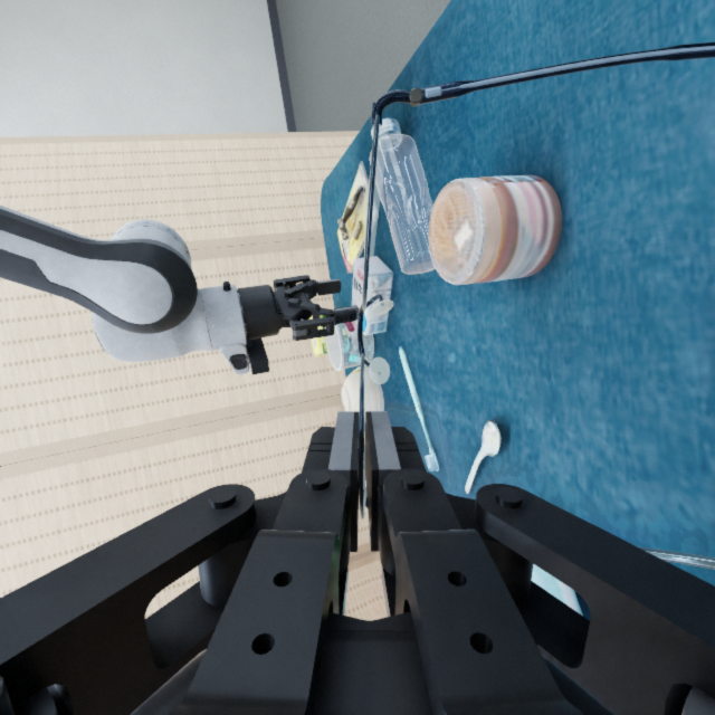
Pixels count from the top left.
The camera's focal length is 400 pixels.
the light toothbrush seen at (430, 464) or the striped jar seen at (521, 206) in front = the striped jar
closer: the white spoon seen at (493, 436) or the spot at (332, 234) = the white spoon seen at (493, 436)
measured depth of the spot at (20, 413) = 1.031 m
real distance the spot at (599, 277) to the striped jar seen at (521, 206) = 0.074 m
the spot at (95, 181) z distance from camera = 1.203 m
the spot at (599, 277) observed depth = 0.279 m
